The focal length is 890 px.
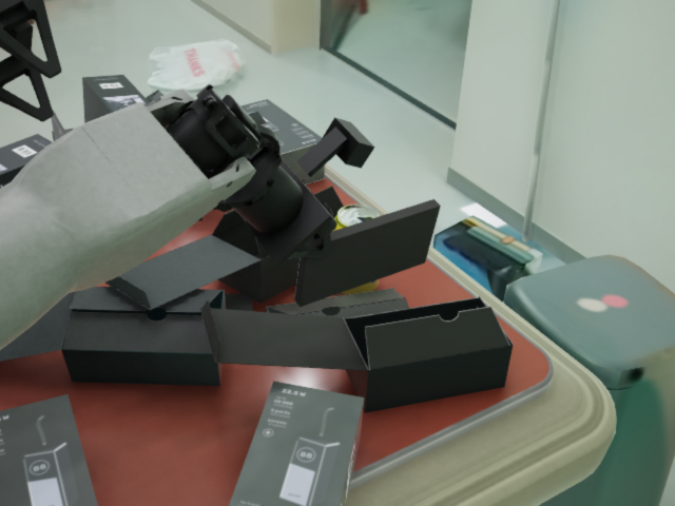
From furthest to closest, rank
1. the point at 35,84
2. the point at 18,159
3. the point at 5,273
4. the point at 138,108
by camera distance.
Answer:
1. the point at 18,159
2. the point at 35,84
3. the point at 138,108
4. the point at 5,273

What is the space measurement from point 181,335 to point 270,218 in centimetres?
27.0

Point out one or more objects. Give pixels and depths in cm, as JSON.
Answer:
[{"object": "open black box", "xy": [461, 347], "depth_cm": 100.3}]

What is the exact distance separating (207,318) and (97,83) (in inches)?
25.26

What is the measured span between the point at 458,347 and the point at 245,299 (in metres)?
0.300

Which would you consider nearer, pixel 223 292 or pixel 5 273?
pixel 5 273

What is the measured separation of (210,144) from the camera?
70.2 cm

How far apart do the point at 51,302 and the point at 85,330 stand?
0.396 meters

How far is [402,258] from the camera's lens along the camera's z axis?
0.989 m

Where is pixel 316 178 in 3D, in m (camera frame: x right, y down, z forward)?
(-0.033, -0.120, 1.432)

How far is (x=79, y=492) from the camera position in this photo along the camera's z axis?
0.813m

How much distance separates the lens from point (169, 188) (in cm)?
64.8

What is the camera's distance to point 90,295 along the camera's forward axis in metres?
1.029

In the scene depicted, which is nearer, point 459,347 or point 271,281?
point 459,347

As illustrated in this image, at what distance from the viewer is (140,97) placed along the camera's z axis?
1.407 meters

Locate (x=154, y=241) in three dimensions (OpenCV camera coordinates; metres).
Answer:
(-0.141, -0.009, 0.680)

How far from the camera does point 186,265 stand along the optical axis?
1.087 m

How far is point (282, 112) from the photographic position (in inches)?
58.27
